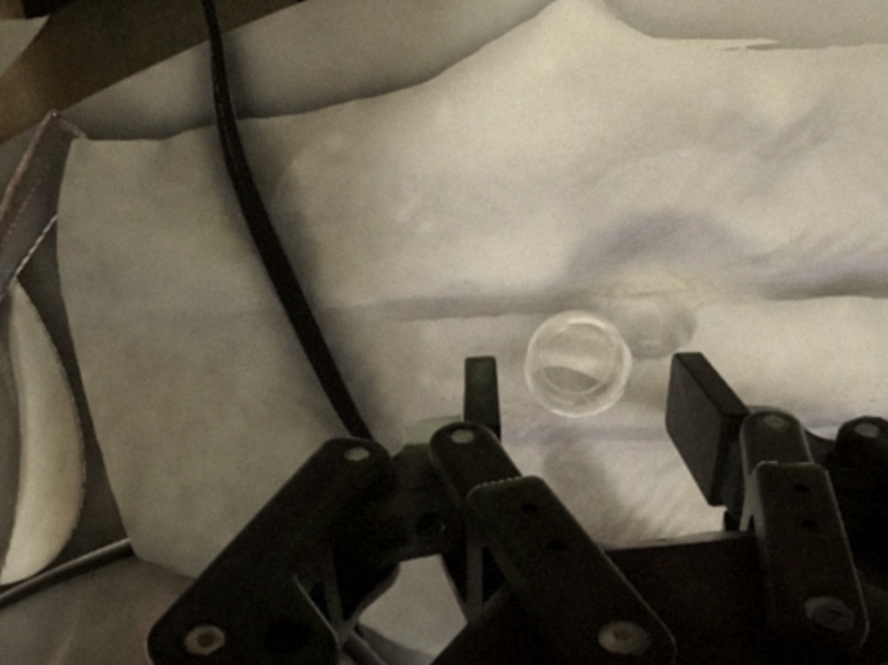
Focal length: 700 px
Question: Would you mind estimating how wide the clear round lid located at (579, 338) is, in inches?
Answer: About 1.2 inches across.

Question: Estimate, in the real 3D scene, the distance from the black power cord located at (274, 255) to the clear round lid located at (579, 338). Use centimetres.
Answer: Best guess: 9.0 centimetres.

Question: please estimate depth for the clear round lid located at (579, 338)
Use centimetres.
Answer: About 19.8 centimetres from the camera.

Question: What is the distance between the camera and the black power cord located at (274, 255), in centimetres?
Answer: Looks like 19.3 centimetres.

